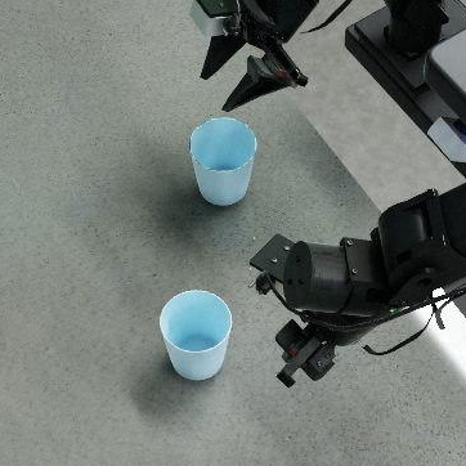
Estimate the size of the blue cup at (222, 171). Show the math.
Actual size ≈ 10.5 cm
Edge pixels: (222, 117), (222, 205)
Size in pixels = 205 - 117 = 88 px
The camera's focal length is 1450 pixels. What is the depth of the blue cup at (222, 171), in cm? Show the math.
Distance from the camera = focal length · actual size / size in pixels = 1450 · 10.5 / 88 = 173.0 cm
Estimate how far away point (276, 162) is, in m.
1.782
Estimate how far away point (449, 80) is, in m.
1.328
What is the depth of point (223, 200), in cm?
173.6
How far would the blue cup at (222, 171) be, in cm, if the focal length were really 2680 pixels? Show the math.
Distance from the camera = focal length · actual size / size in pixels = 2680 · 10.5 / 88 = 319.8 cm
